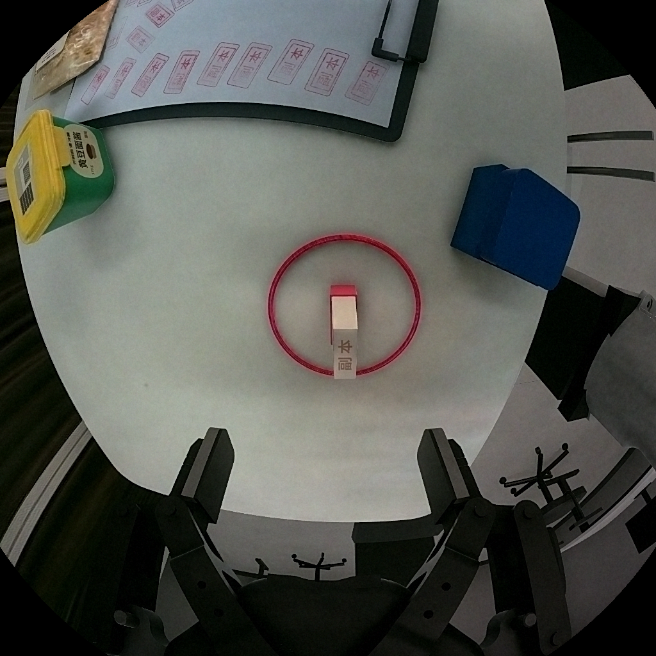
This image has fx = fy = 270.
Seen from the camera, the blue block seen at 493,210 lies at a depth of 12.5 centimetres.
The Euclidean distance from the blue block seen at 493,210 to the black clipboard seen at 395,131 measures 8.0 centimetres.
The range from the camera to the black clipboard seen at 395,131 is 14.0 centimetres.
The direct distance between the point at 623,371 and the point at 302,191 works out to 34.6 centimetres.
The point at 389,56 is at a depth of 10.9 centimetres.
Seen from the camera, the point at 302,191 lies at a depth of 16.5 centimetres.
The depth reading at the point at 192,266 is 19.0 centimetres.
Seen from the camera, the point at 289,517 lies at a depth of 36.9 centimetres.
